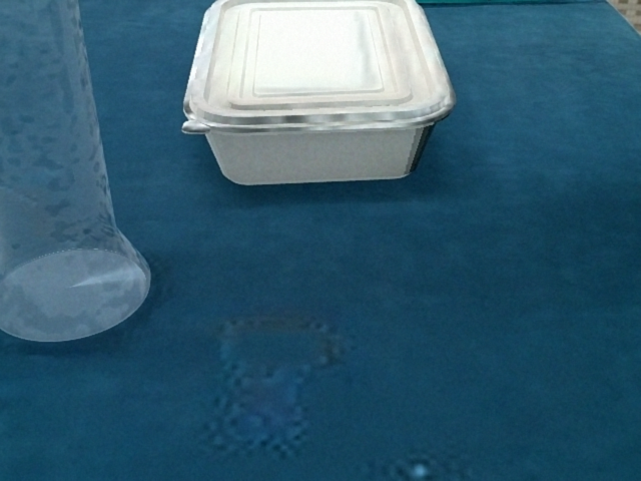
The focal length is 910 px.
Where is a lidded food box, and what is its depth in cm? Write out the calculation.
Pixel: (335, 160)
Opposite edges: (217, 160), (426, 146)
Span in the image = √((426 − 217)² + (160 − 146)²) = 209 px
Physical span ≈ 10.0 cm
Depth = focal length × physical span / span in the image = 910 × 10.0 / 209 = 43.5 cm
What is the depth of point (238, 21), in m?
0.520
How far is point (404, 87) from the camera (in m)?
0.439
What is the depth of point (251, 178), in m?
0.439
